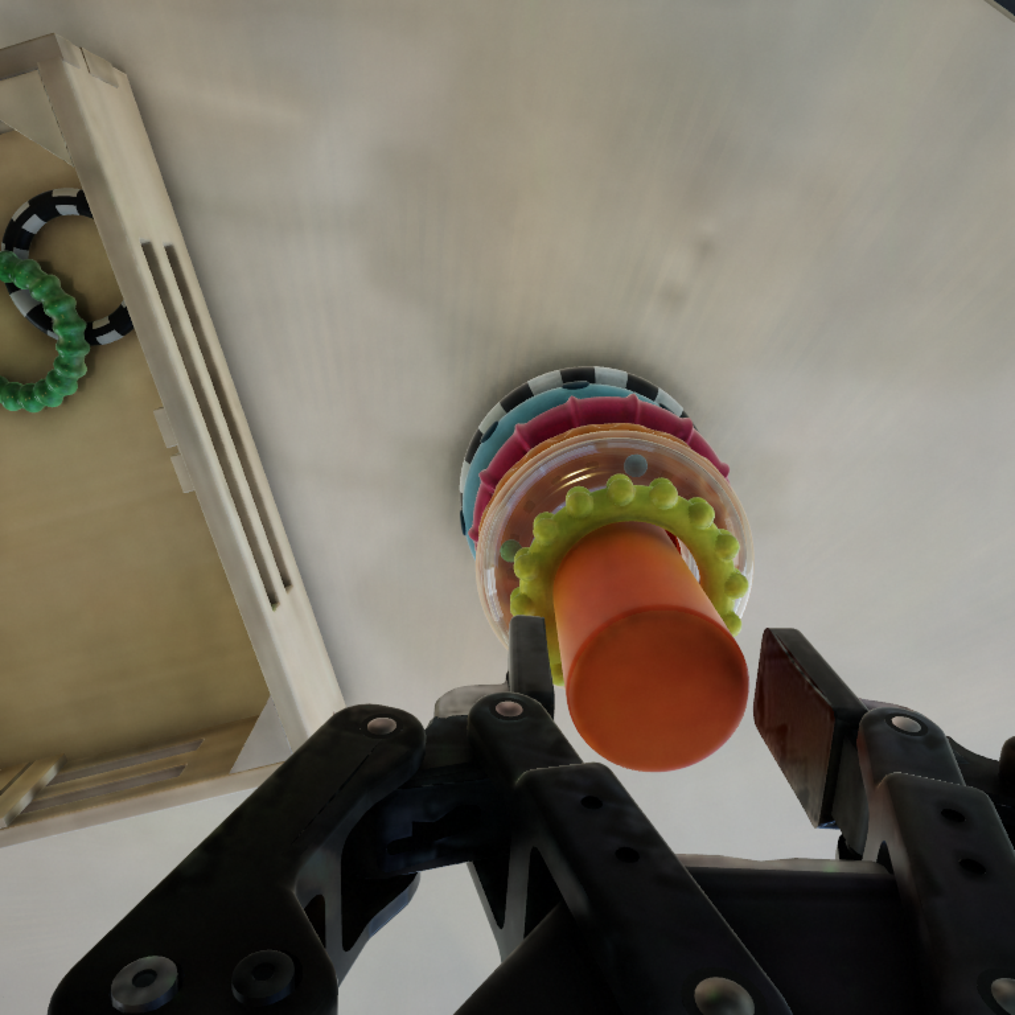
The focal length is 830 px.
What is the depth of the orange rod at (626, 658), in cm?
18.2
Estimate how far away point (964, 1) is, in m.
0.313
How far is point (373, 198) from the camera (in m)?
0.332
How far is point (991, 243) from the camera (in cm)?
33.5
